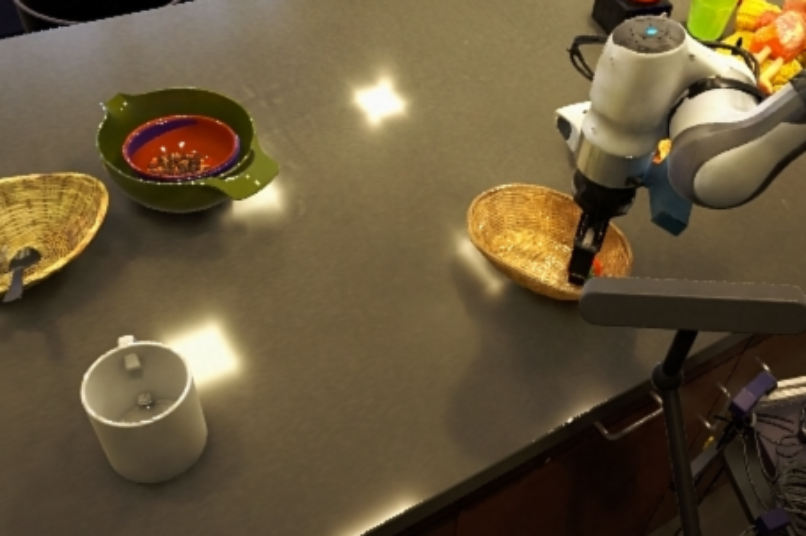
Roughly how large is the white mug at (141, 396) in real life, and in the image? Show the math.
Real size ≈ 14.6 cm
Edges: (117, 343), (177, 475)
Size in pixels = √((177 − 117)² + (475 − 343)²) = 145 px
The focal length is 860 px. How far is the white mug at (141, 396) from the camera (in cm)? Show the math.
Depth = focal length × real size / size in pixels = 860 × 14.6 / 145 = 86.6 cm
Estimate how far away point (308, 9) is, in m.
1.448
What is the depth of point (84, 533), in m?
0.822
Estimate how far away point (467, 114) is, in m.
1.325
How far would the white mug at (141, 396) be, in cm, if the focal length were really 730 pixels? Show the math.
Depth = focal length × real size / size in pixels = 730 × 14.6 / 145 = 73.5 cm
